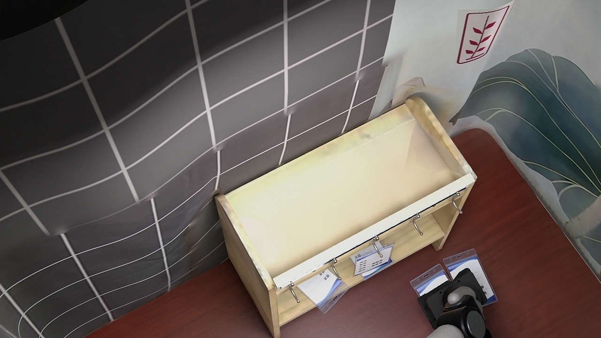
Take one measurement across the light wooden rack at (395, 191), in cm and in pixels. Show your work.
True size ≈ 45.5 cm
Edge pixels: (237, 272), (459, 150)
Size in pixels = √((459 − 237)² + (272 − 150)²) = 253 px
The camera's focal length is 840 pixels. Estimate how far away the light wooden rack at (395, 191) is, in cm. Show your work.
Depth = focal length × true size / size in pixels = 840 × 45.5 / 253 = 151.1 cm
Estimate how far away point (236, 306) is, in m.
1.678
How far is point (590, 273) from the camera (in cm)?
171.4
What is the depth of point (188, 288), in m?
1.692
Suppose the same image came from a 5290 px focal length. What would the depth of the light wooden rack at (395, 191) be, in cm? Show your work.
Depth = focal length × true size / size in pixels = 5290 × 45.5 / 253 = 951.4 cm
